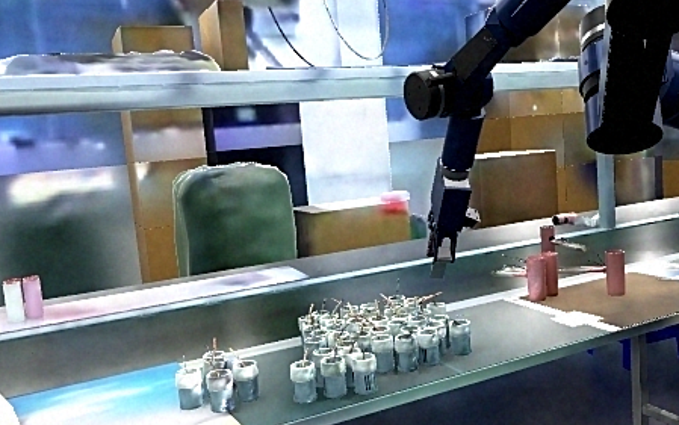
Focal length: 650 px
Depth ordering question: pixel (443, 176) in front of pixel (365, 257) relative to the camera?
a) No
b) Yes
b

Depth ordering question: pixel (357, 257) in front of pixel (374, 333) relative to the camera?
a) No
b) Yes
a

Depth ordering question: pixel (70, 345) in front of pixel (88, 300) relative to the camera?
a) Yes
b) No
a

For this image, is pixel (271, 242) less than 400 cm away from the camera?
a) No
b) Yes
b

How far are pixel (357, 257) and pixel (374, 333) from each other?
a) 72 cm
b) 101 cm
b

